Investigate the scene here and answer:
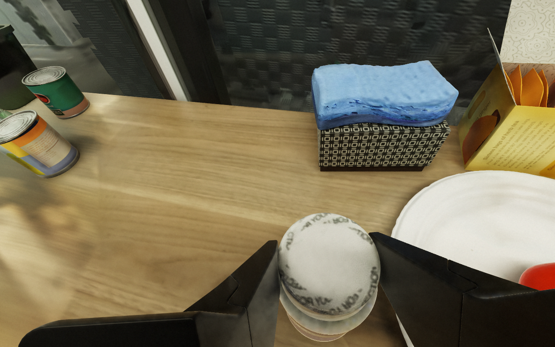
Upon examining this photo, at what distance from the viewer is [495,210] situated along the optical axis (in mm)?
220

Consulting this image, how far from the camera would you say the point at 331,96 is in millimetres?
201

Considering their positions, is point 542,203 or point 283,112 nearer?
point 542,203

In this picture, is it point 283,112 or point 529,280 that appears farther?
point 283,112

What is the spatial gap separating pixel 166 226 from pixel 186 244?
0.032 m

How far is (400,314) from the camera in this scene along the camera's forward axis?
0.269 ft

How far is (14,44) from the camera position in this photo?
1.259 ft

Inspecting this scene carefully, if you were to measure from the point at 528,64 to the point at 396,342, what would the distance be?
0.269m

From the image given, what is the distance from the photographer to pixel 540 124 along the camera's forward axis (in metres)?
0.194

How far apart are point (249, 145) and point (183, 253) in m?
0.145

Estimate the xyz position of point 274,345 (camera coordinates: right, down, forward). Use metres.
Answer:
(-0.002, 0.125, 0.177)

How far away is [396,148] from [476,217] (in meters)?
0.093

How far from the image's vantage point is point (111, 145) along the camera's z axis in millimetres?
329

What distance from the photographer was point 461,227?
214mm

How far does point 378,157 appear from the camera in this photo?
0.239 m

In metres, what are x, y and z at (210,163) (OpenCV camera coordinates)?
(-0.081, -0.012, 0.292)

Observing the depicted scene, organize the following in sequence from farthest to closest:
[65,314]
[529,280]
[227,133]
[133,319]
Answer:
[227,133] → [65,314] → [529,280] → [133,319]
